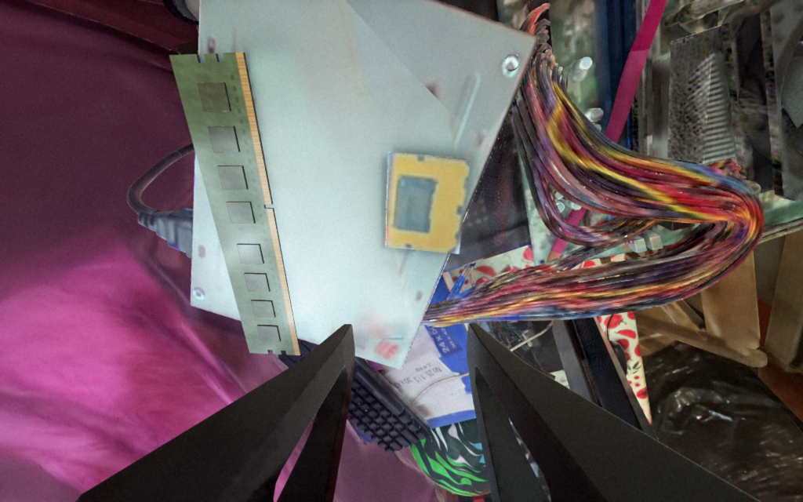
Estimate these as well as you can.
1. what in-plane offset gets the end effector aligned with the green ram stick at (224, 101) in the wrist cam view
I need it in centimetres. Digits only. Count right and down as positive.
(-6.7, -7.8)
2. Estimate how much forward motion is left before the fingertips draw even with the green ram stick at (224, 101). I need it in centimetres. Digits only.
3.4
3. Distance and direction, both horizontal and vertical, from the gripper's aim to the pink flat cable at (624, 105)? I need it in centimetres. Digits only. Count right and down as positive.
(10.1, -7.6)
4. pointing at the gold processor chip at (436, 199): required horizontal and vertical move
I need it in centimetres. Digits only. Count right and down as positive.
(1.0, -4.4)
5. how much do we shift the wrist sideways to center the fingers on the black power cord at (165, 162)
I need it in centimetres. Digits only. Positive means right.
-17.7
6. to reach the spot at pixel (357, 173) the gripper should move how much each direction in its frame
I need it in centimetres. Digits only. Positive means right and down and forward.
(-2.1, -5.2, 3.2)
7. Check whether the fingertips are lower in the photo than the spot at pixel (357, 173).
yes
